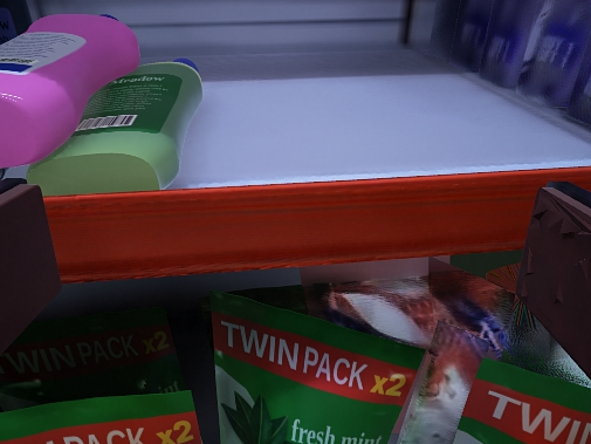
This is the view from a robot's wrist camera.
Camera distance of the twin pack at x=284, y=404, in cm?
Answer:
34.0 centimeters
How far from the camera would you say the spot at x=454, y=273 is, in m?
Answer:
0.368 meters
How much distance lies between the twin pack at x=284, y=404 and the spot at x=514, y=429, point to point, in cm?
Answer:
16.0 centimeters
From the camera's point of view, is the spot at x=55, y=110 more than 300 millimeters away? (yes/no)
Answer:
no
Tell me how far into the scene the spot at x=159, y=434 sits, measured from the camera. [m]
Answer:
0.277 meters
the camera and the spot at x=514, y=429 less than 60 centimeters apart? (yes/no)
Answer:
yes
